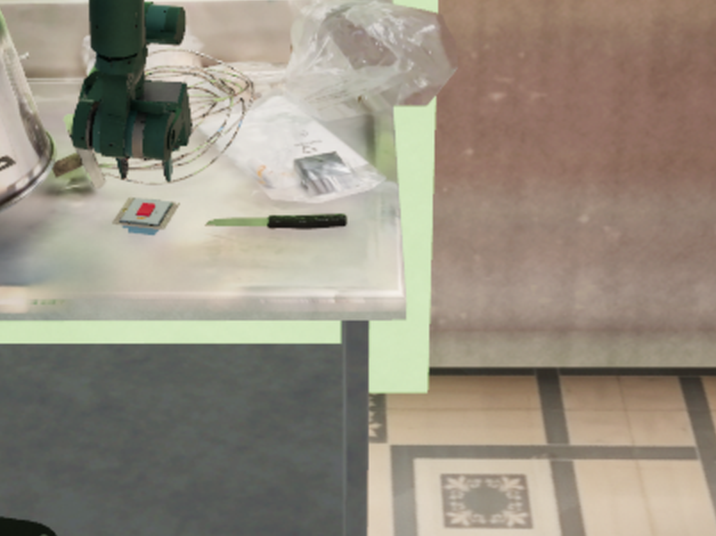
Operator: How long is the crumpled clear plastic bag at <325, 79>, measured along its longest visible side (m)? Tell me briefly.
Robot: Roughly 0.28m.
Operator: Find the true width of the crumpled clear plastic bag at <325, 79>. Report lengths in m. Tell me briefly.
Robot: Best guess: 0.19m.
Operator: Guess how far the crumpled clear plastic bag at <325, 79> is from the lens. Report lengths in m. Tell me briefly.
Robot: Somewhere near 3.15m.
